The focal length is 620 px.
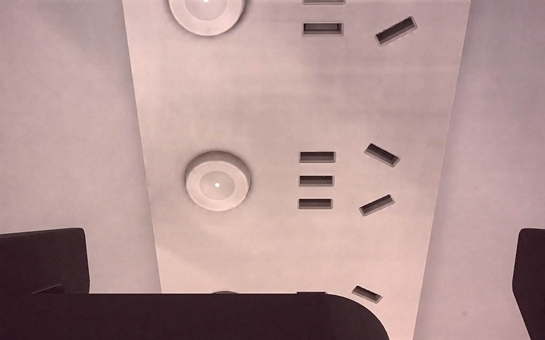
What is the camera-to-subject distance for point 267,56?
0.124 m

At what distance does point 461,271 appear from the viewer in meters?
0.196

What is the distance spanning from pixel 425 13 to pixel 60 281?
8.5cm

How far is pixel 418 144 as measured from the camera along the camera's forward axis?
0.444 feet

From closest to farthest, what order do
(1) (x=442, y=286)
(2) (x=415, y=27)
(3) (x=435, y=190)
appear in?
1. (2) (x=415, y=27)
2. (3) (x=435, y=190)
3. (1) (x=442, y=286)

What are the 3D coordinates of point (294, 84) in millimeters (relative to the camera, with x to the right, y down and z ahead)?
(5, -18, 128)

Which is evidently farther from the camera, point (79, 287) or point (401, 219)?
point (401, 219)

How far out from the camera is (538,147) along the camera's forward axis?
0.171 m

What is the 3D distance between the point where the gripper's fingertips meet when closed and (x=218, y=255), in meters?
0.030

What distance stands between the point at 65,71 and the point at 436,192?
97 millimetres

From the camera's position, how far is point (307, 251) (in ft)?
0.498

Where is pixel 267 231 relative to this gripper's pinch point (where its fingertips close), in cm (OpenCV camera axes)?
(-0.7, -0.4, 1.8)

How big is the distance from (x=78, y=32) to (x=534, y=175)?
129mm

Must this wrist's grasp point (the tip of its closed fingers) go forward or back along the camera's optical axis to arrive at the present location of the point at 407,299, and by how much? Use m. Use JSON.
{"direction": "forward", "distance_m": 0.030}

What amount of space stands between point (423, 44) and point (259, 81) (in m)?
0.033

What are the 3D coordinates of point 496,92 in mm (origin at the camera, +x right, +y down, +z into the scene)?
(58, -20, 162)

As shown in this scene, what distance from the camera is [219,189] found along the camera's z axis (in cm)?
14.0

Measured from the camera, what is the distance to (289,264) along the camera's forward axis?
154 millimetres

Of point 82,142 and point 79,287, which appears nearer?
point 79,287

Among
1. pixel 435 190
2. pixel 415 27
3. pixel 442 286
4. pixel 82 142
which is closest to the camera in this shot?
pixel 415 27

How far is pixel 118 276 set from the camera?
19.8 centimetres

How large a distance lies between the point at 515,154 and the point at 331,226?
0.061 metres

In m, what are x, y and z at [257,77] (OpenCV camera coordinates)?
(-0.003, -0.019, 0.127)

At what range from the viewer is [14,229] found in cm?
18.8

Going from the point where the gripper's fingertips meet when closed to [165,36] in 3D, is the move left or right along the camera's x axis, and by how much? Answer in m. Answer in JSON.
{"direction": "left", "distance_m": 0.027}
